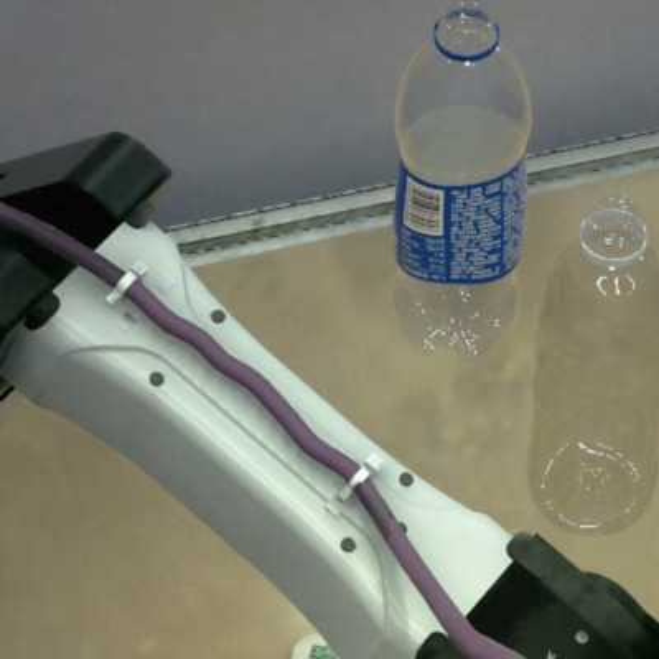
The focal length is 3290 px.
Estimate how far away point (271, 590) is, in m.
1.582
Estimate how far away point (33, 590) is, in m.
1.576
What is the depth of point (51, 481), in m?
1.618
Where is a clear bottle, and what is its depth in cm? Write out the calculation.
Pixel: (457, 267)
Edges: (397, 180), (527, 184)
Size in the image = sqrt((527 - 397)^2 + (184 - 180)^2) = 130 px
Physical size: about 6.3 cm
Depth = focal length * physical size / size in the image = 3290 * 6.3 / 130 = 159.4 cm
